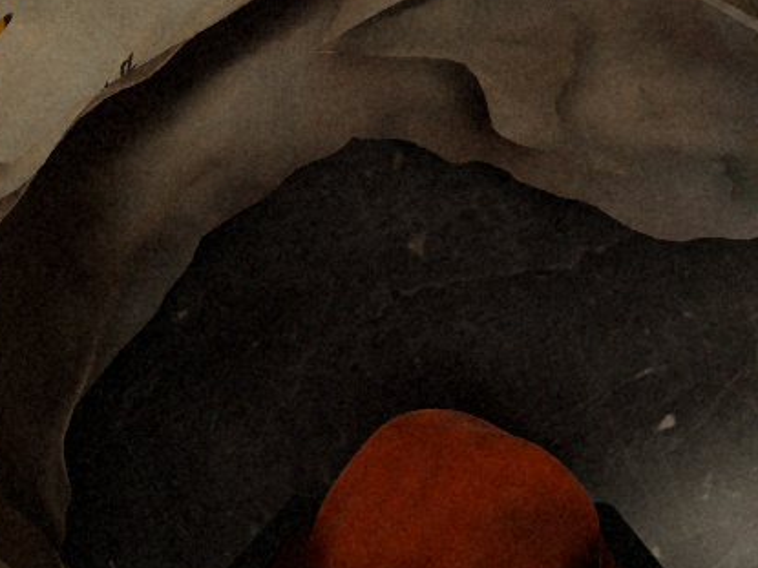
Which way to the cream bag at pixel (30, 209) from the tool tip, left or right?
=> left
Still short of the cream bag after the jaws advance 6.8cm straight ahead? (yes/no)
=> yes
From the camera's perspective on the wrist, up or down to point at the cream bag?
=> up
